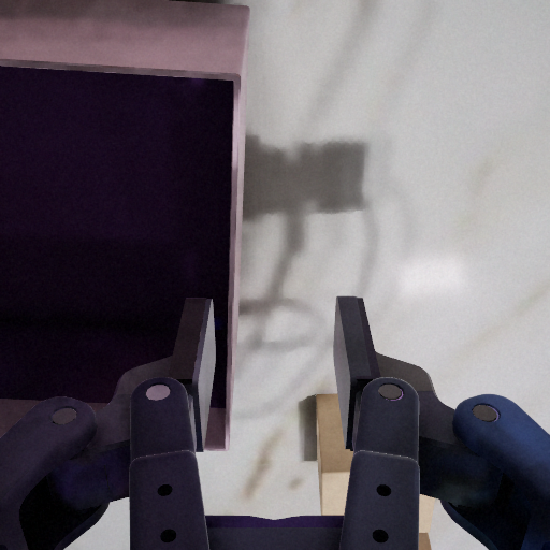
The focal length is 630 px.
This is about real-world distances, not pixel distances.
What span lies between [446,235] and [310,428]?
0.13 m

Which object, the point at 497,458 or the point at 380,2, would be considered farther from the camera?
the point at 380,2

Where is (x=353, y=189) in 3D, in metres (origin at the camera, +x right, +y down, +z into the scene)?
(0.031, -0.034, 0.252)

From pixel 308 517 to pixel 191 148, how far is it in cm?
16.2

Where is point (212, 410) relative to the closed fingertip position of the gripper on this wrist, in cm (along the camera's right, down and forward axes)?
(-2.5, 4.1, 7.5)

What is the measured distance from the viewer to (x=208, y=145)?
239 millimetres

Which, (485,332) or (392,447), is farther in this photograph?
(485,332)

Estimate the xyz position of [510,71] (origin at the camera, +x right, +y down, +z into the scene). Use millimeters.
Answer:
(84, -72, 225)

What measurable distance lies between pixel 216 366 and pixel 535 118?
16.1 cm

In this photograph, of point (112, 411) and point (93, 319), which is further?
point (93, 319)

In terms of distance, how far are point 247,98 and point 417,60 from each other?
0.202 ft

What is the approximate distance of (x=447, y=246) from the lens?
268 millimetres

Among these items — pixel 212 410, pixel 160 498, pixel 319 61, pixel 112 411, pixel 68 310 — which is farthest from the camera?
pixel 68 310

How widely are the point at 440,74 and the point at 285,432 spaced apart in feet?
0.65

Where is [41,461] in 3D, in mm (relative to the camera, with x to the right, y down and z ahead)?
(-44, 35, 118)

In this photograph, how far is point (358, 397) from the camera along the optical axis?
0.458 ft

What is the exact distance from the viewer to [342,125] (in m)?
0.24

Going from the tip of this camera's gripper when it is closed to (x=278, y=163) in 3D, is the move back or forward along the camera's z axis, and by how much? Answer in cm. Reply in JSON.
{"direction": "forward", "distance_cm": 6.8}

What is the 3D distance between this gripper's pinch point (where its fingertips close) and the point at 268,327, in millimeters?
117

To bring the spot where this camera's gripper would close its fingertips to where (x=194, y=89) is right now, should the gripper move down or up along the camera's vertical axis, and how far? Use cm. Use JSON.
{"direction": "up", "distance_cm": 8.0}

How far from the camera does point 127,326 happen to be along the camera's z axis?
29.1 centimetres

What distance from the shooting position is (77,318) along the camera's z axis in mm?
289

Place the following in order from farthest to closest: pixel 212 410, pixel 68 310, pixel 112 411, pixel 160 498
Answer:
pixel 68 310, pixel 212 410, pixel 112 411, pixel 160 498

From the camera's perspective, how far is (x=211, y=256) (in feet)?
0.88

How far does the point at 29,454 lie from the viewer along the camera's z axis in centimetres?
11.8

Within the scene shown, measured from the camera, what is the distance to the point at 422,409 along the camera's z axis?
0.14m

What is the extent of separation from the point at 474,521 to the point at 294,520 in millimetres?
45
